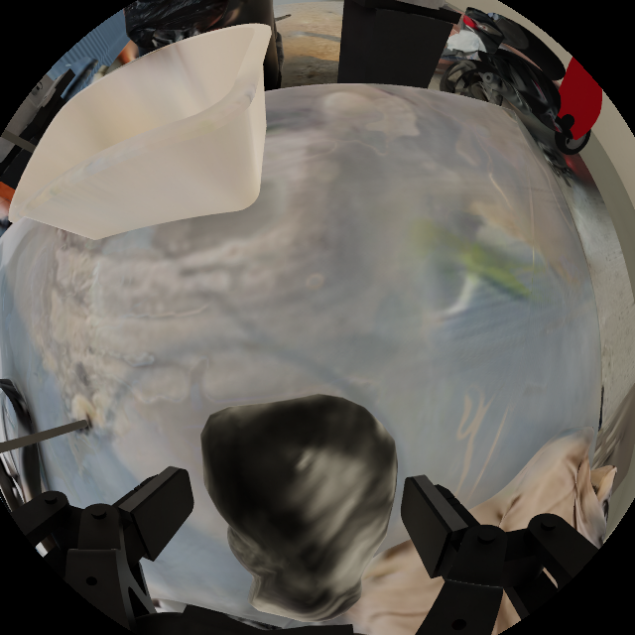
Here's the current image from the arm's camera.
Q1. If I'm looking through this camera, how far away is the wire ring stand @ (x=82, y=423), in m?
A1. 0.092 m

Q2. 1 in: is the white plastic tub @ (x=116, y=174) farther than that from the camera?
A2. yes

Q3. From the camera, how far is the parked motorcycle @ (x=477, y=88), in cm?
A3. 80.3 cm

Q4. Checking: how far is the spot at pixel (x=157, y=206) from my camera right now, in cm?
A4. 8.6 cm

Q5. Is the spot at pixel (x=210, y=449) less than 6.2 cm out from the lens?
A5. no

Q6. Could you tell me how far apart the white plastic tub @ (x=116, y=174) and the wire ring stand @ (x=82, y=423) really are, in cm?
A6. 13.6 cm

